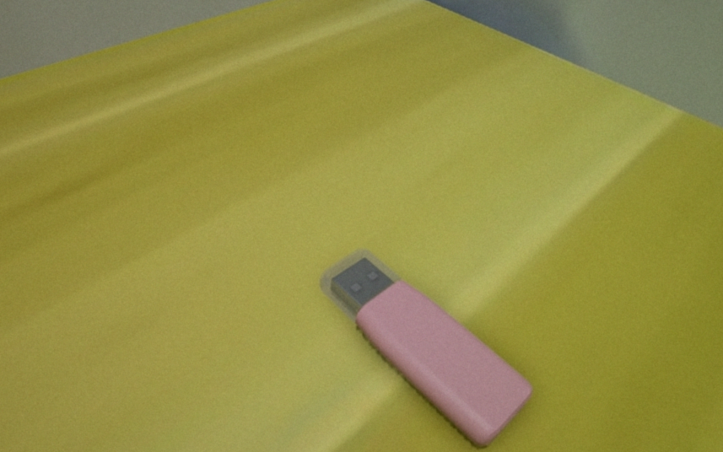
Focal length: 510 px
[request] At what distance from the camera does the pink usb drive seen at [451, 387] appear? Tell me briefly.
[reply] 10.7 centimetres, roughly.
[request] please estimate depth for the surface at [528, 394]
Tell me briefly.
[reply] Approximately 10.8 centimetres.
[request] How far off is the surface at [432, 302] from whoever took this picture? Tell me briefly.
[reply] 12.3 centimetres.
